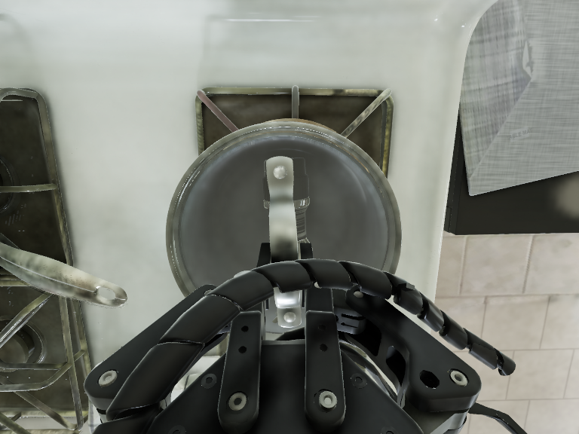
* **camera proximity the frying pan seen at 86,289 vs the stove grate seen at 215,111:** The frying pan
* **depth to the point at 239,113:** 13 inches
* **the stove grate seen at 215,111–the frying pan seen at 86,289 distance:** 8 inches
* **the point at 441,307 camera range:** 54 inches
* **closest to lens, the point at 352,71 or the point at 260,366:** The point at 260,366
